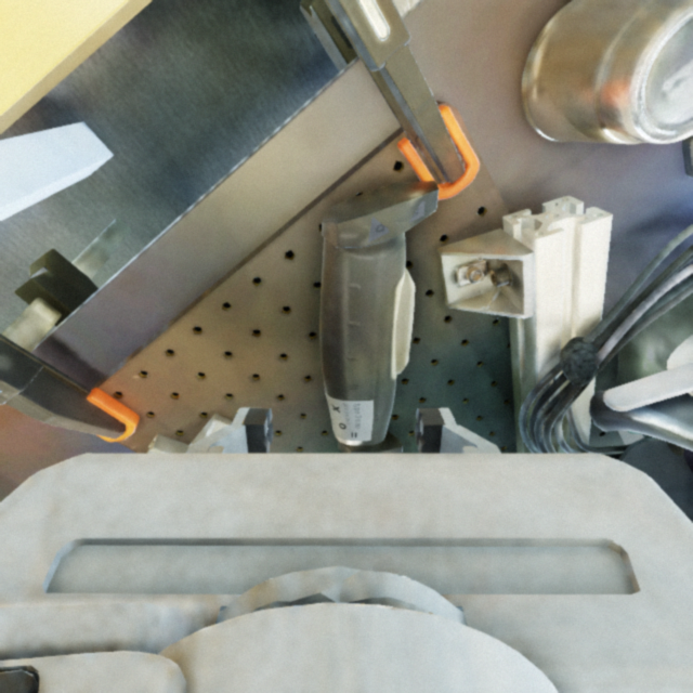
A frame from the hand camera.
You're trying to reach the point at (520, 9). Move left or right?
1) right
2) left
1) right
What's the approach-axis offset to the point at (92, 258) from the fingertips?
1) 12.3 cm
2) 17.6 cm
2) 17.6 cm
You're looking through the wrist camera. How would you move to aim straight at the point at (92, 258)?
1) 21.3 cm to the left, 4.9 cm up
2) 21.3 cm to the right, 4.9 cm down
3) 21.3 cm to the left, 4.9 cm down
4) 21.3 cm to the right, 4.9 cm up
1) 21.3 cm to the left, 4.9 cm up
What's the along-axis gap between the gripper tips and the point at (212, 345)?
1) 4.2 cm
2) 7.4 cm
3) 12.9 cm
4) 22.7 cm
2) 7.4 cm
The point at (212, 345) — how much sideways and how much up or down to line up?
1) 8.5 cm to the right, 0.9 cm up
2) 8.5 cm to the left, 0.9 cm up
2) 8.5 cm to the left, 0.9 cm up
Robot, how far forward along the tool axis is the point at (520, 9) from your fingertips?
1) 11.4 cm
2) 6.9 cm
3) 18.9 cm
2) 6.9 cm
